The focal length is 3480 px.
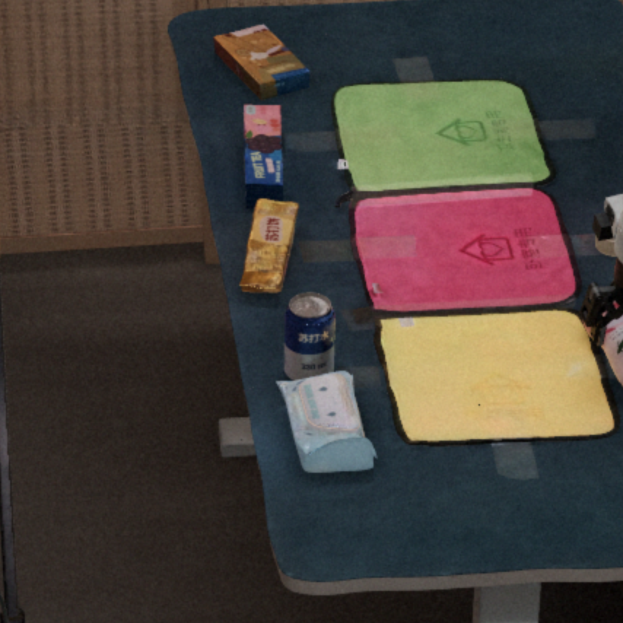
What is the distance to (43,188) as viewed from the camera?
19.445 feet

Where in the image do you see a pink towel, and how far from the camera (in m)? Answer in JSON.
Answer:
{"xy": [493, 223], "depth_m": 4.888}

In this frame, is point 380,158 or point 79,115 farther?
point 79,115

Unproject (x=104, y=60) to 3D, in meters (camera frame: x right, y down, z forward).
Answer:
(-0.344, -0.417, 5.787)

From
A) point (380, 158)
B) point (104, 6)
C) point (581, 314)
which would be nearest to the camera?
point (581, 314)

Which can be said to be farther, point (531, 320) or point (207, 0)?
point (207, 0)

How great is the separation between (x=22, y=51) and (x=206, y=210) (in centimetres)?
45.5

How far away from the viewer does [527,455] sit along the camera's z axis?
4463 millimetres

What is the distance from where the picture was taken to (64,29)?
5743 mm

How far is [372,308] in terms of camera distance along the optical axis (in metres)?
4.717

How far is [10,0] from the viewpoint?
569.9cm

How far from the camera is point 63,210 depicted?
595.9cm

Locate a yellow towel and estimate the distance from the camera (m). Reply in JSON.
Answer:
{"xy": [480, 401], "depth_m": 4.548}

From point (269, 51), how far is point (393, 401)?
2.781 ft

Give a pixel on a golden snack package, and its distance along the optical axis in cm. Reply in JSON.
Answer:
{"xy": [280, 232], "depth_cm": 478.8}

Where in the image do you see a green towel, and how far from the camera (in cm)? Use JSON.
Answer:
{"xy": [493, 127], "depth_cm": 509.3}

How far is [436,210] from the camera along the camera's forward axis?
491.3 cm

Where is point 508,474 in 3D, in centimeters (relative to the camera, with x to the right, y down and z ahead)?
(25.1, 20.8, 443.1)

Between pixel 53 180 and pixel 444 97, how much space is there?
993mm

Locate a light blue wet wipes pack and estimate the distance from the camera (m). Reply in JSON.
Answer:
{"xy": [321, 451], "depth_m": 4.405}

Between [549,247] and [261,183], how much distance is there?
1.355 ft

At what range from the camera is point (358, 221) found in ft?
16.041
